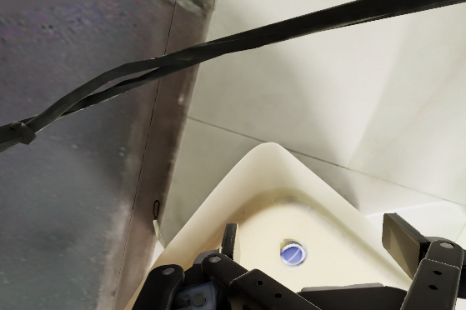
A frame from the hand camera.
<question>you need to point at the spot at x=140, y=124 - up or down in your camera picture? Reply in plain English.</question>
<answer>Direction: up.</answer>
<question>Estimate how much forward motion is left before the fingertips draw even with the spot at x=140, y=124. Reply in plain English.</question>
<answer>14.2 inches in the pointing direction.</answer>
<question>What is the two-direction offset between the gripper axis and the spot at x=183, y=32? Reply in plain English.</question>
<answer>Shift 6.3 inches to the left and 7.6 inches up.</answer>
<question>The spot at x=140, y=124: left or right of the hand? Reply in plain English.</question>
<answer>The spot at x=140, y=124? left.</answer>
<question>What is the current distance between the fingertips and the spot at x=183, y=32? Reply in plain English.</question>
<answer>17.4 inches.</answer>
